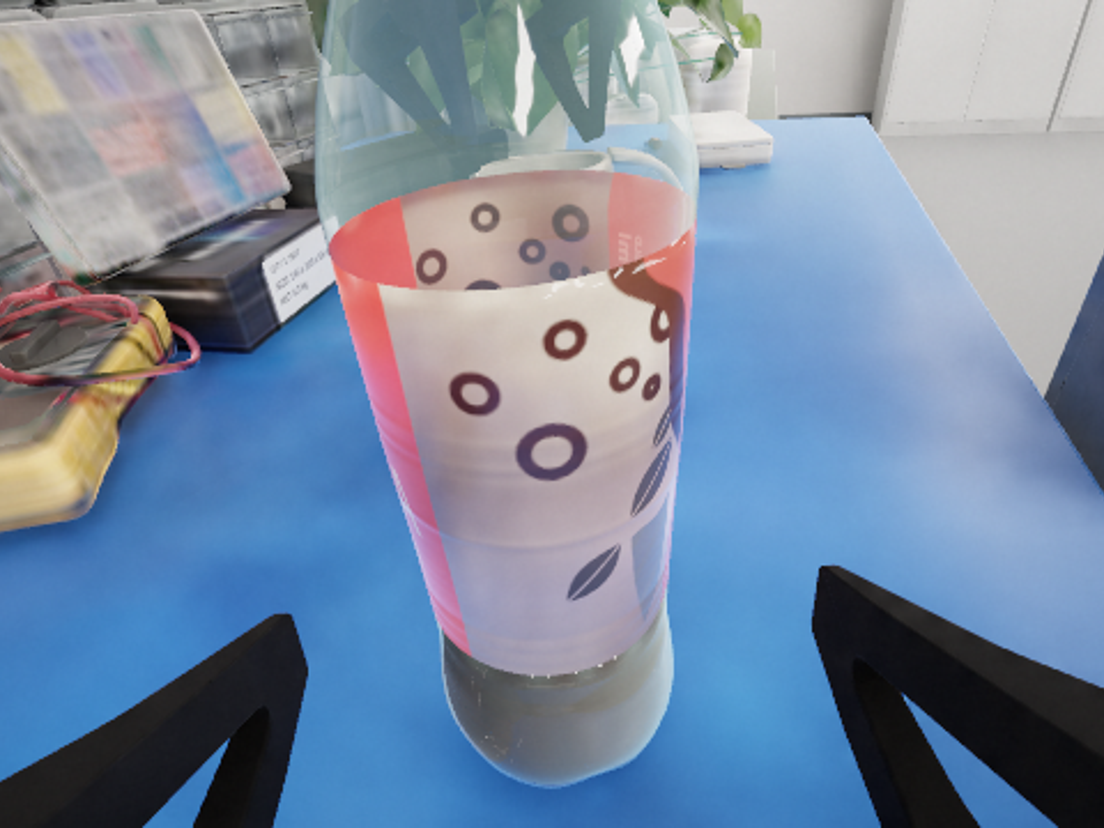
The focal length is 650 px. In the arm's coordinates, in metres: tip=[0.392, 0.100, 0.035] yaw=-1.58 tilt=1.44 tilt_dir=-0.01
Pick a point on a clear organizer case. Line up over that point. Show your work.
Clear organizer case: pixel (129, 169)
Going straight down, the gripper lands: below the image
Error right in the image ≈ -0.248 m
Error up in the image ≈ 0.345 m
Image right, in the arm's axes = (cos(yaw), sin(yaw)) = (cos(-1.58), sin(-1.58)) = (-0.009, -1.000)
Image up, in the arm's axes = (-sin(yaw), cos(yaw)) = (1.000, -0.009)
Move = error right · image right + error up · image up = -0.248 · (-0.009, -1.000) + 0.345 · (1.000, -0.009) = (0.347, 0.245) m
Goal = tip + move = (0.392, 0.100) + (0.347, 0.245) = (0.739, 0.345) m
Length of the move = √(0.347² + 0.245²) = 0.425 m
Already lined up (within 0.02 m)? 0.425 ≥ 0.02, so no
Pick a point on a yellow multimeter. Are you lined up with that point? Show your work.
Yellow multimeter: pixel (51, 465)
Going straight down, the gripper lands: below the image
Error right in the image ≈ -0.204 m
Error up in the image ≈ 0.138 m
Image right, in the arm's axes = (cos(yaw), sin(yaw)) = (cos(-1.58), sin(-1.58)) = (-0.009, -1.000)
Image up, in the arm's axes = (-sin(yaw), cos(yaw)) = (1.000, -0.009)
Move = error right · image right + error up · image up = -0.204 · (-0.009, -1.000) + 0.138 · (1.000, -0.009) = (0.140, 0.203) m
Goal = tip + move = (0.392, 0.100) + (0.140, 0.203) = (0.532, 0.303) m
Length of the move = √(0.140² + 0.203²) = 0.247 m
Lined up (within 0.02 m)? 0.247 ≥ 0.02, so no
